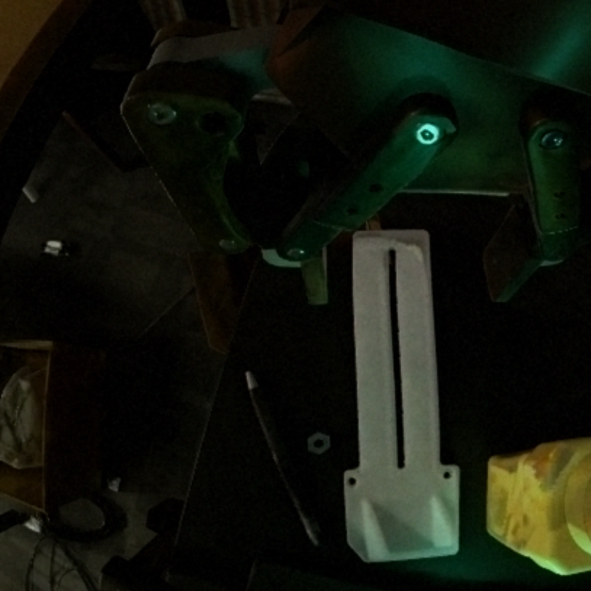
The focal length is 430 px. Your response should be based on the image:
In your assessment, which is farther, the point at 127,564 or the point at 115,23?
the point at 115,23

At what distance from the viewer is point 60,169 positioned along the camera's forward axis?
111.8cm

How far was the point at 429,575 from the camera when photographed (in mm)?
186

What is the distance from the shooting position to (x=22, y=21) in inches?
6.70

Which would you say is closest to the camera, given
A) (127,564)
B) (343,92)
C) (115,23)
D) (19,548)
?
(343,92)

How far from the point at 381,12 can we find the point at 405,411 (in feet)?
0.611

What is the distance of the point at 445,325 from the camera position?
0.209 m

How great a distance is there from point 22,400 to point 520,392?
2.975ft

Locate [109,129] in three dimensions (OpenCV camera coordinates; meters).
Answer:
(-0.555, -0.482, 1.127)

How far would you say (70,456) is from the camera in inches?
32.55

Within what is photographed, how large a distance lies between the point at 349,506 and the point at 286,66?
19.2 cm

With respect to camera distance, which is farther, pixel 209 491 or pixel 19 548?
pixel 19 548

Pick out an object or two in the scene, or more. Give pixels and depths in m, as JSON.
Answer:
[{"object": "stylus", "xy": [285, 472], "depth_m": 0.195}, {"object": "white bracket", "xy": [376, 532], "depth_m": 0.189}]

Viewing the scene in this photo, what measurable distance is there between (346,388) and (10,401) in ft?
2.761

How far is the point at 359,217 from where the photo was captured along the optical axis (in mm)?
95

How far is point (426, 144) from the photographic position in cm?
7.4

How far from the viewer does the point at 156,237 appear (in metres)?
1.051

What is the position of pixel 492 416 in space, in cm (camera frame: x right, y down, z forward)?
(10.1, 6.2, 19.9)
